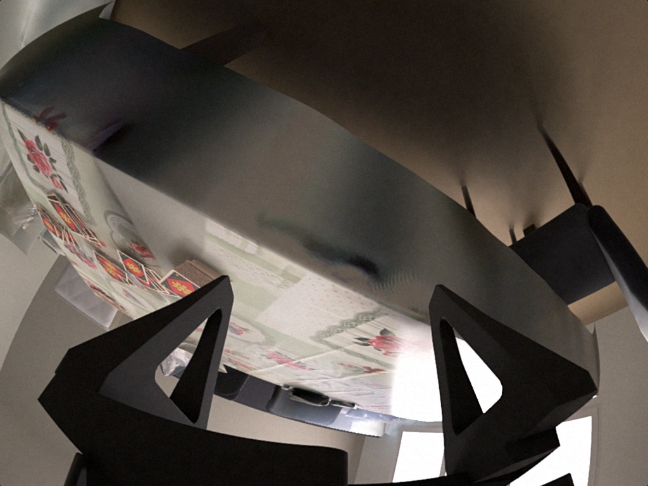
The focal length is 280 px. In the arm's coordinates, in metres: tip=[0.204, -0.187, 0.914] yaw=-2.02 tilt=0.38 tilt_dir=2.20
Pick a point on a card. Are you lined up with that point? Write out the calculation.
Card: pixel (172, 280)
Where the gripper would land: (393, 26)
Error right in the image ~ -0.203 m
Error up in the image ~ -0.162 m
Image right, in the arm's axes = (cos(yaw), sin(yaw)) = (cos(-2.02), sin(-2.02)) = (-0.434, -0.901)
Image up, in the arm's axes = (-sin(yaw), cos(yaw)) = (0.901, -0.434)
Move = error right * image right + error up * image up = -0.203 * (-0.434, -0.901) + (-0.162) * (0.901, -0.434) = (-0.058, 0.253) m
Goal = tip + move = (0.204, -0.187) + (-0.058, 0.253) = (0.146, 0.066) m
Length of the move = sqrt((-0.058)**2 + 0.253**2) = 0.260 m
Lined up (within 0.02 m)? 0.260 >= 0.02, so no
